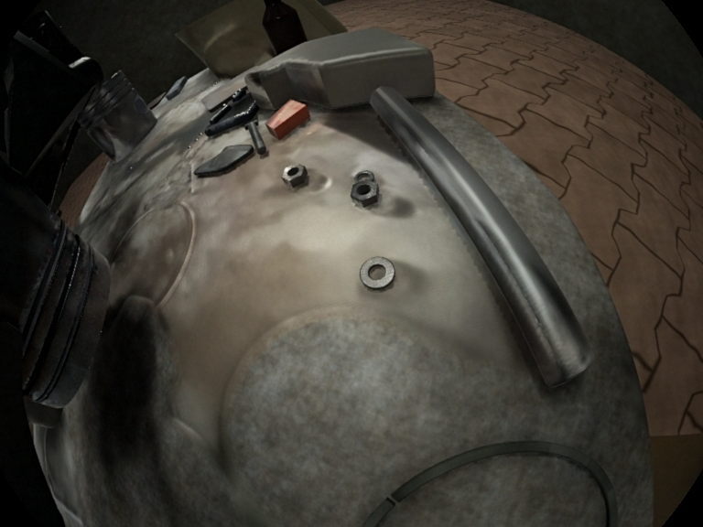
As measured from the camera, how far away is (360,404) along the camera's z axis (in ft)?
0.327

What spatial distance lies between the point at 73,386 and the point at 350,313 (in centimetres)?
14.7

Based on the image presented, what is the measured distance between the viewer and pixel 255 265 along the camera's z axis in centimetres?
14.5

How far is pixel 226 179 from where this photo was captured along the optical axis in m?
0.194

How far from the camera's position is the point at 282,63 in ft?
0.632

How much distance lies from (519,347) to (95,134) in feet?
1.842

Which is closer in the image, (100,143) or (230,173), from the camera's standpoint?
(230,173)

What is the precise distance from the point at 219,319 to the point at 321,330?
5.9 centimetres

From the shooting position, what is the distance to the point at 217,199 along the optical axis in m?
0.185

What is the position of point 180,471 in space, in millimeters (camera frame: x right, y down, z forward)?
(-87, 106, 96)

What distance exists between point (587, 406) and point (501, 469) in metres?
0.043

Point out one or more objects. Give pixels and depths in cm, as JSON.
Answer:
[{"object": "grey casting", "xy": [319, 60], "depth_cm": 17.0}, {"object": "black bracket", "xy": [244, 111], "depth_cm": 23.1}, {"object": "long steel bar", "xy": [509, 266], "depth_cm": 9.2}, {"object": "silver piston", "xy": [116, 123], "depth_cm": 28.8}]

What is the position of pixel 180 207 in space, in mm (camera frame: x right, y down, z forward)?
(-139, -46, 196)

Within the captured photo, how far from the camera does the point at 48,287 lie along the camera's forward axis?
71mm

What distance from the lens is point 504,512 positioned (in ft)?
0.208

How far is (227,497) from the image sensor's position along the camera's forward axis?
0.286 feet

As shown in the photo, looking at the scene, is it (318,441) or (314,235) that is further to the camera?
(314,235)
